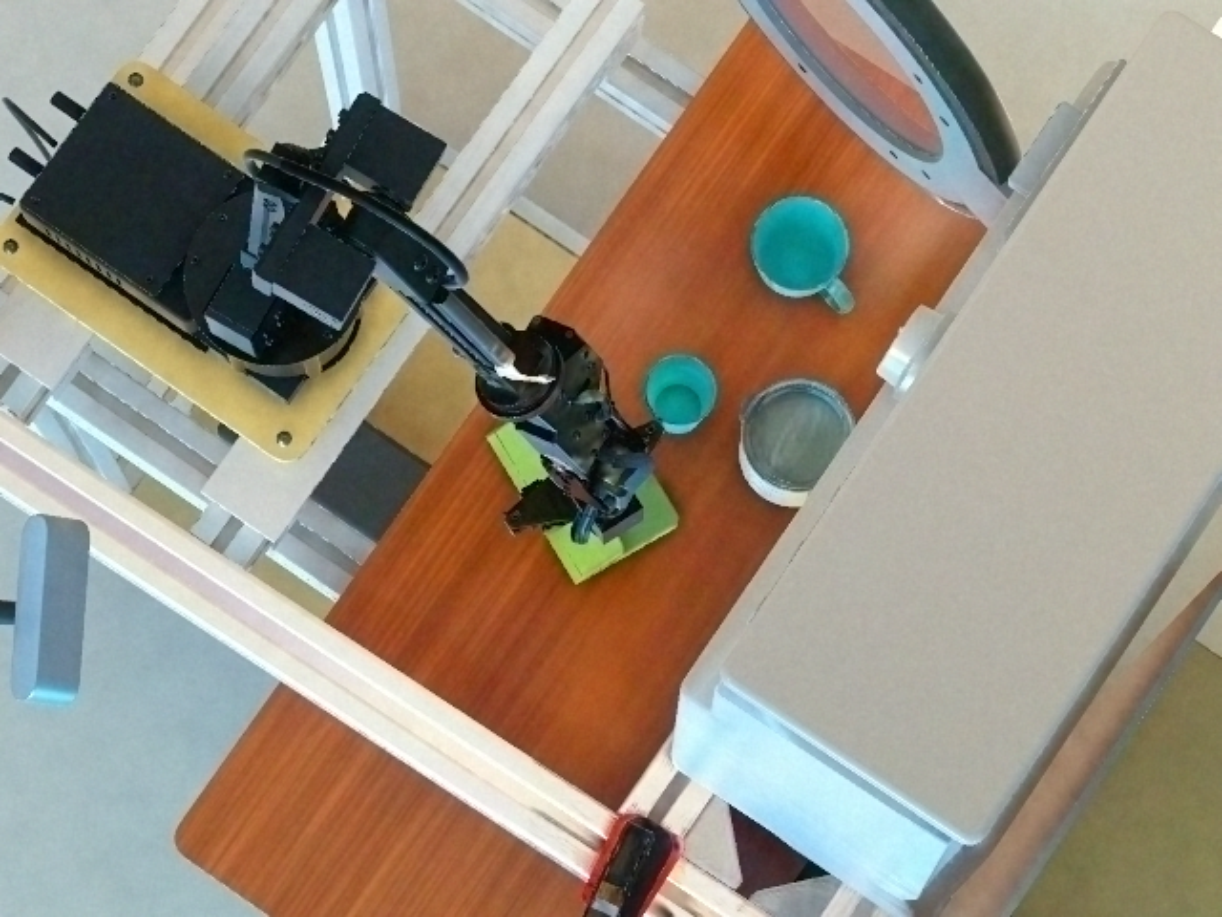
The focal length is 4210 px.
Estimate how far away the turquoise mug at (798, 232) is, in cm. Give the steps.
Real span ≈ 5.9 cm
Endpoints: (796, 197), (803, 295)
Span in pixels = √((803 − 796)² + (295 − 197)²) = 98 px
Distance from the camera = focal length × real span / span in pixels = 4210 × 5.9 / 98 = 253.5 cm
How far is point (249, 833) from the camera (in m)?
2.39
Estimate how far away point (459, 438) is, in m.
2.43
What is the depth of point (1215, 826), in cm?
254.5
